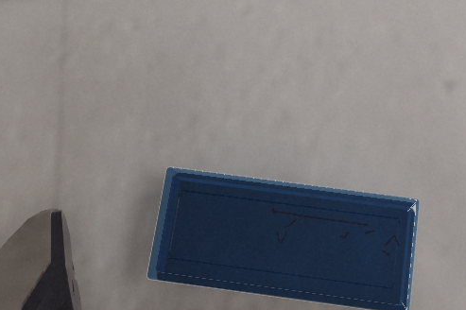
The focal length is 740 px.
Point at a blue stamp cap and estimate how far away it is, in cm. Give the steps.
Location: (365, 252)
Edge pixels: (156, 222), (414, 257)
Size in the image = sqrt((414 - 156)^2 + (257 - 222)^2) = 260 px
Actual size: about 4.8 cm
Distance from the camera = focal length * actual size / size in the image = 740 * 4.8 / 260 = 13.7 cm
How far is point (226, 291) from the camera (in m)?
0.14
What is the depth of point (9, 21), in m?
0.16
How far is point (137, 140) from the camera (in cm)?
15.3
